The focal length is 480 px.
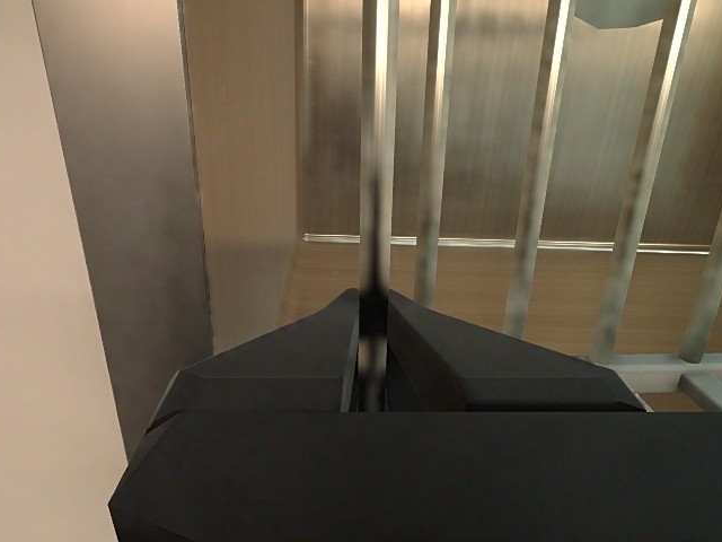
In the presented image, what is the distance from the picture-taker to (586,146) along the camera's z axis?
0.983ft

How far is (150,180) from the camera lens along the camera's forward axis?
86 mm

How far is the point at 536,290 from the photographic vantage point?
0.27 meters

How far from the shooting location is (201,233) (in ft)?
0.30

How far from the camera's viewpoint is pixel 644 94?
0.29 metres

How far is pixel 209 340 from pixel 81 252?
3.0 cm

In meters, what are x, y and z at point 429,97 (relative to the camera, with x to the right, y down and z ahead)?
(0.017, -0.044, 0.124)

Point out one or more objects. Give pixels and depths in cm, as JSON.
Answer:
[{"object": "metal dish rack", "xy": [689, 376], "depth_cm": 15.6}]

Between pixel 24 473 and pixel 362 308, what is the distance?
95 millimetres

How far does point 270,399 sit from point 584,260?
0.30 metres

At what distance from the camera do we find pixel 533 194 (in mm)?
134

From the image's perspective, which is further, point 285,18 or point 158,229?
point 285,18

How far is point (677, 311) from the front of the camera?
0.26 meters

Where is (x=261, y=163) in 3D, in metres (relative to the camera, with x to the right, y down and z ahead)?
(-0.033, -0.036, 0.160)

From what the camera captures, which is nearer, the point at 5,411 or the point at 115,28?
the point at 115,28

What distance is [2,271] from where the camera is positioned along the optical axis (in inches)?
3.73

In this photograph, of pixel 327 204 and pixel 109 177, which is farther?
pixel 327 204
